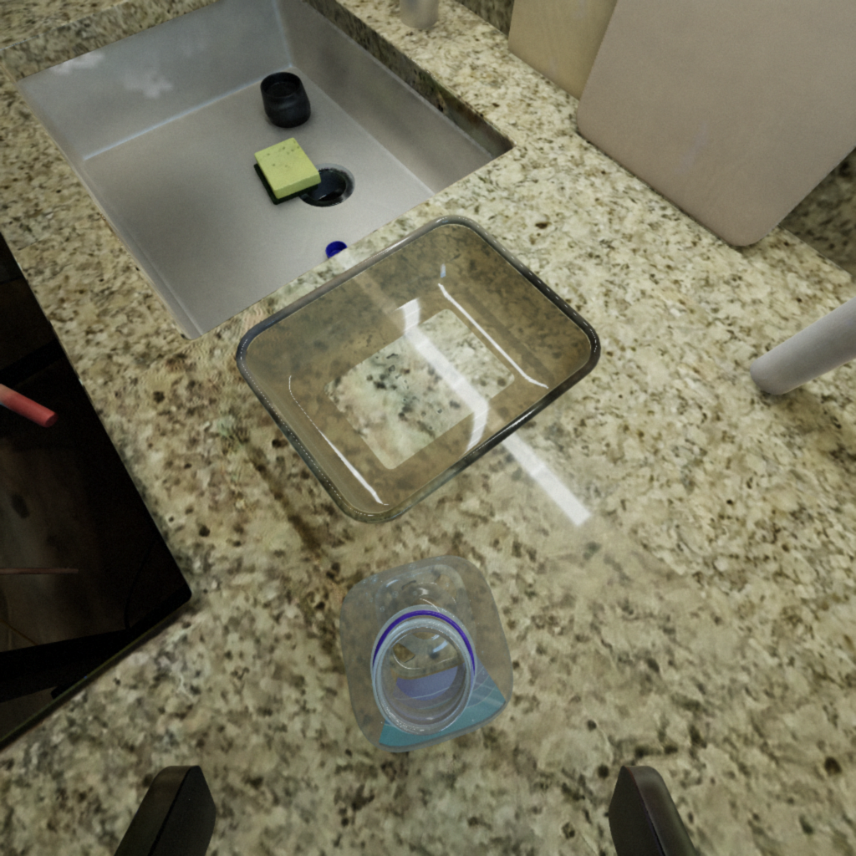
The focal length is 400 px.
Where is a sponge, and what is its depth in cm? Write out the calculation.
Location: (283, 185)
Edge pixels: (261, 181), (310, 160)
Apparent span = sqrt((310 - 261)^2 + (181 - 160)^2) = 53 px
Physical span: about 7.9 cm
Distance = focal length * physical span / apparent span = 400 * 7.9 / 53 = 59.6 cm
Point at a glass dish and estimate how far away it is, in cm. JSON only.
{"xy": [423, 282], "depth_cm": 35.7}
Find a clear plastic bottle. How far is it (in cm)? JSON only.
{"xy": [462, 687], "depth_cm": 10.7}
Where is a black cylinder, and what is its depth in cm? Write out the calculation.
Location: (278, 99)
Edge pixels: (263, 105), (306, 94)
Apparent span = sqrt((306 - 263)^2 + (105 - 94)^2) = 44 px
Physical span: about 6.8 cm
Distance = focal length * physical span / apparent span = 400 * 6.8 / 44 = 61.8 cm
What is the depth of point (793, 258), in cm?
37.7
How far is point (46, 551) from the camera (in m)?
1.093
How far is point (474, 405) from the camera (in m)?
0.324
